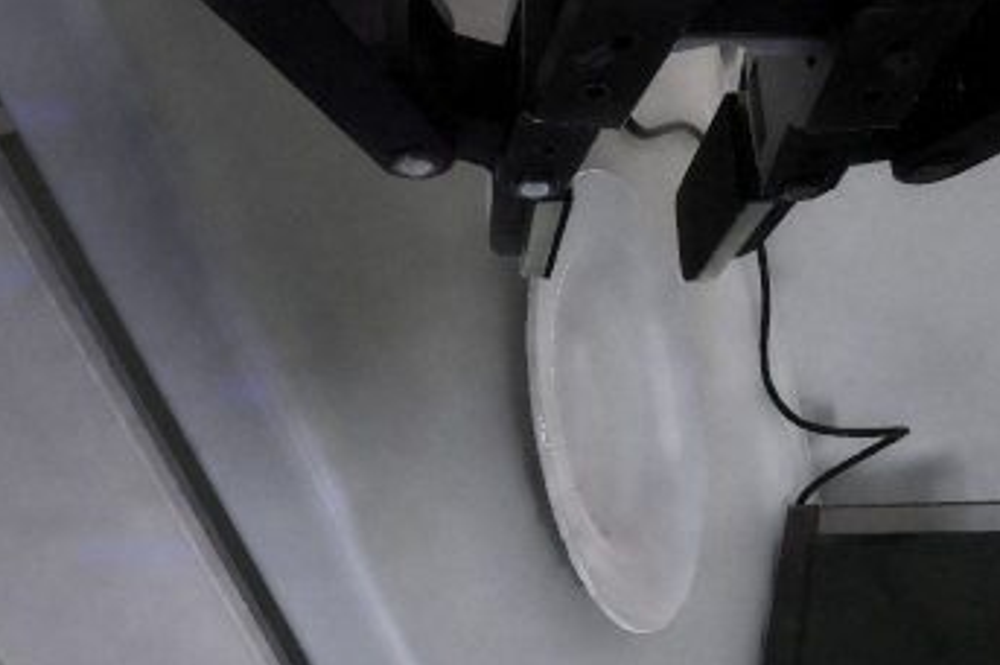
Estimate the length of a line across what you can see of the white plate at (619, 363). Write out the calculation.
Real span ≈ 17.9 cm
Edge pixels: (588, 172), (645, 632)
Span in the image = √((645 − 588)² + (632 − 172)²) = 464 px
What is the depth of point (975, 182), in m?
0.60
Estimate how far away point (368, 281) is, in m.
0.21
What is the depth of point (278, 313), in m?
0.18
